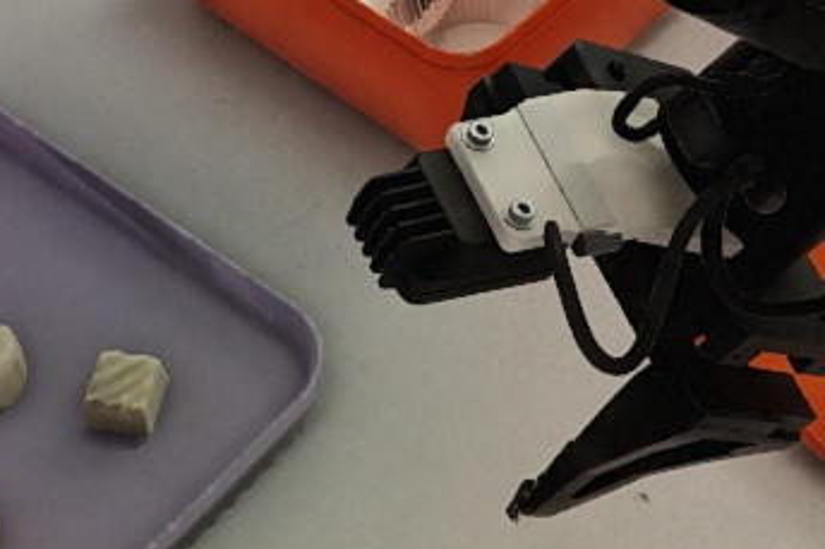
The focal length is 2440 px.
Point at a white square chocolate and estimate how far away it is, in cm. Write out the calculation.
Pixel: (113, 399)
Edges: (119, 431), (132, 355)
Size in the image = sqrt((132 - 119)**2 + (431 - 355)**2) = 77 px
True size ~ 2.8 cm
Distance from the camera = focal length * true size / size in the image = 2440 * 2.8 / 77 = 88.7 cm
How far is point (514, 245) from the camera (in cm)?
61.2
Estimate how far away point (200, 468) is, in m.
0.86
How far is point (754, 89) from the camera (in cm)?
63.0
